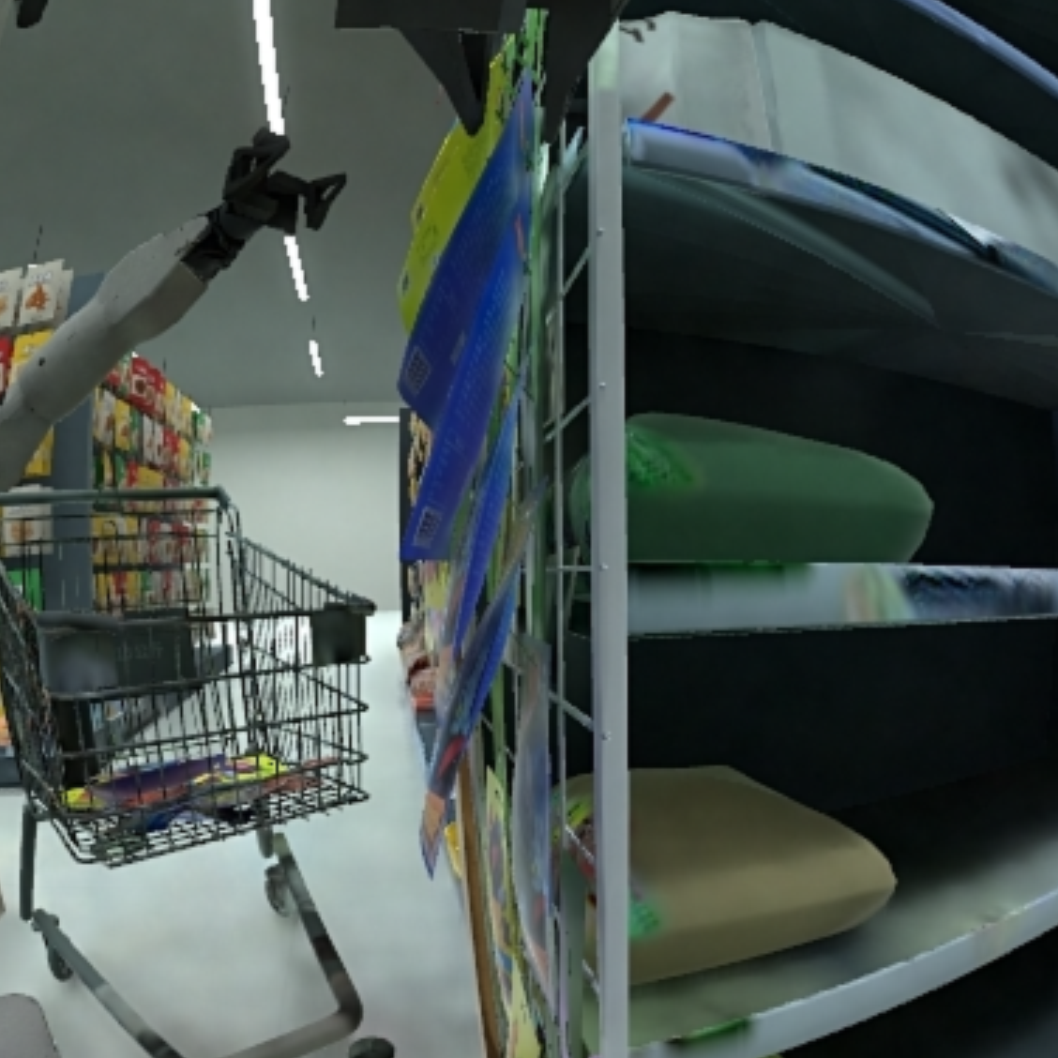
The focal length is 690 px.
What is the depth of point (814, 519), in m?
0.417
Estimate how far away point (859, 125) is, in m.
0.369
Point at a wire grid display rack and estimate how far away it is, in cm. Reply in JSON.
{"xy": [612, 1020], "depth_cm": 29.3}
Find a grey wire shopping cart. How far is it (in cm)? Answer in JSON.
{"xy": [167, 668], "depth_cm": 100.5}
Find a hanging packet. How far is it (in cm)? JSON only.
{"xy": [536, 831], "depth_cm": 27.4}
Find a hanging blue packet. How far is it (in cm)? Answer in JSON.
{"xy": [491, 330], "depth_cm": 25.2}
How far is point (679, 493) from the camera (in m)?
0.383
